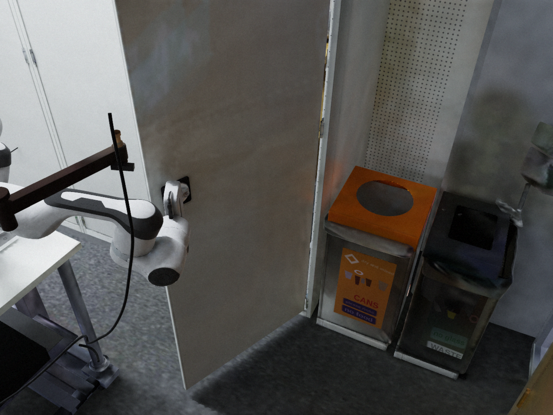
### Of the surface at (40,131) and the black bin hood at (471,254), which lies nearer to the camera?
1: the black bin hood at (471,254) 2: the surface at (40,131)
1: the black bin hood at (471,254)

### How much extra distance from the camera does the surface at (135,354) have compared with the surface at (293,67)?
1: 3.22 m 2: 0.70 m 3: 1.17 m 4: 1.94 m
2: 0.70 m

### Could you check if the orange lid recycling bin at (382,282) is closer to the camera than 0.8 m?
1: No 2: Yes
1: No

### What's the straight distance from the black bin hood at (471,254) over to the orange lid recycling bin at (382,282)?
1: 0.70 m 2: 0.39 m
2: 0.39 m

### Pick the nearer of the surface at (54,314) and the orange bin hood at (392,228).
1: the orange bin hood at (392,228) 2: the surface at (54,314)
1: the orange bin hood at (392,228)

